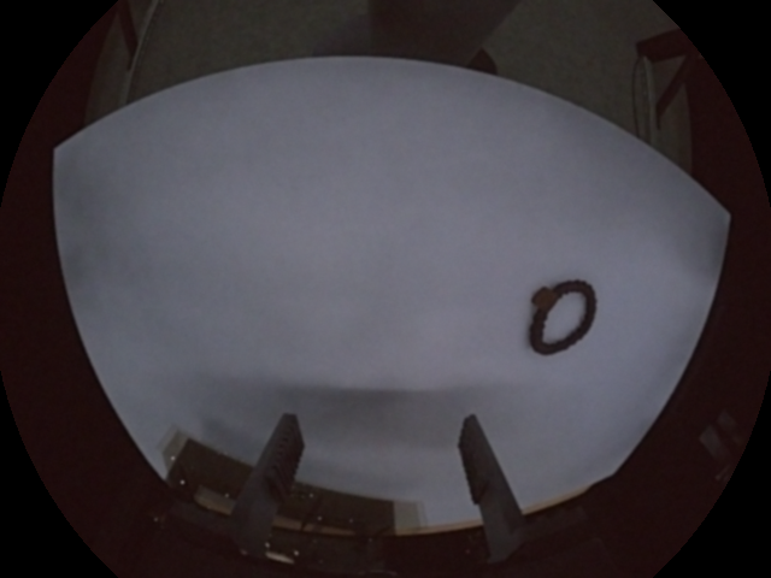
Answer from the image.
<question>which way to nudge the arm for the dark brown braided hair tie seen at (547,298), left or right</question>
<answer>Right.</answer>
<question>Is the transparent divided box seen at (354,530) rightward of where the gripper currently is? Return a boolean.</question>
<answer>False</answer>
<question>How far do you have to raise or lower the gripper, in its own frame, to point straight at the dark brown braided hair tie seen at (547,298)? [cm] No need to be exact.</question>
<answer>5 cm up.</answer>
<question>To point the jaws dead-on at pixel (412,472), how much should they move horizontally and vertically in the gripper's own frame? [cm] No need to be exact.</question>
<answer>3 cm to the right, 13 cm down.</answer>
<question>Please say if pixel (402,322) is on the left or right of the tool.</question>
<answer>Right.</answer>
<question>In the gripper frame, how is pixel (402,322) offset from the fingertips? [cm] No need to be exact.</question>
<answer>1 cm to the right, 4 cm up, 6 cm forward.</answer>
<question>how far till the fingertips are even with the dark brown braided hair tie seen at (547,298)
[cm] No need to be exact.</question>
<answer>5 cm.</answer>
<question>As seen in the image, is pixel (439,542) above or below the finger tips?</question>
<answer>Below.</answer>
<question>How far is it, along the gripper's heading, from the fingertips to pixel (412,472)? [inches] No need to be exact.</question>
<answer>3 in.</answer>
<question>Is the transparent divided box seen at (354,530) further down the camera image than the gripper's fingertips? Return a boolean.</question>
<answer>True.</answer>
